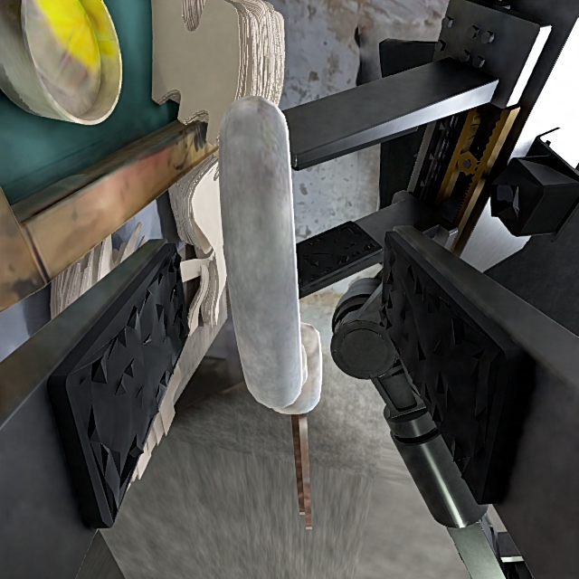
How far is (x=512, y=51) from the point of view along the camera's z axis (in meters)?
0.141

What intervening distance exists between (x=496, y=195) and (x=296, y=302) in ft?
0.396

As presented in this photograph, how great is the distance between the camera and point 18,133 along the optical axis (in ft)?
0.712

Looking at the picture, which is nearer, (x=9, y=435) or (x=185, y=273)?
(x=9, y=435)

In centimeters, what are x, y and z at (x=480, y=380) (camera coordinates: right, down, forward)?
(2.2, 1.1, 4.8)

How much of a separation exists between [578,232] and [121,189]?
0.661m

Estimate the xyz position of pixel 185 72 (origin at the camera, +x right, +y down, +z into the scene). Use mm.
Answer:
(-82, -171, 325)

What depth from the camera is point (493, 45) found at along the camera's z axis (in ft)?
0.477

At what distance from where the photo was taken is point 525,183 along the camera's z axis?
0.509 feet

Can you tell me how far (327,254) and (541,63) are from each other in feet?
0.339

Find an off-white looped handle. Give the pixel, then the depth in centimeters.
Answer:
(271,342), 9.0 centimeters

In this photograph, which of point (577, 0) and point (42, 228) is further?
point (42, 228)

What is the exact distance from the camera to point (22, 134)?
219 millimetres

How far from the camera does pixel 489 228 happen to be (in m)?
0.212

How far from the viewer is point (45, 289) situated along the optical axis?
0.950 ft

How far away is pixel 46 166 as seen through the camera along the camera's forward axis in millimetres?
237

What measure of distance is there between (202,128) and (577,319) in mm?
699
